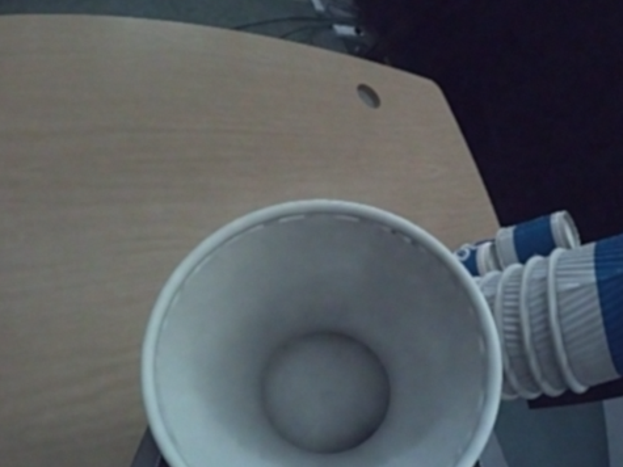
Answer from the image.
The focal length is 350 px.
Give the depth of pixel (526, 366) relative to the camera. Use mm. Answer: 135 millimetres
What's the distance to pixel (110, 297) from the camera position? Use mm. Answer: 241 millimetres
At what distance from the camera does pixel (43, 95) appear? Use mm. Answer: 244 millimetres
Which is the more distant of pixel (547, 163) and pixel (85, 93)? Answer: Pixel (547, 163)
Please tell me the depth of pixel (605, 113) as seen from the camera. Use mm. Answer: 1017 millimetres
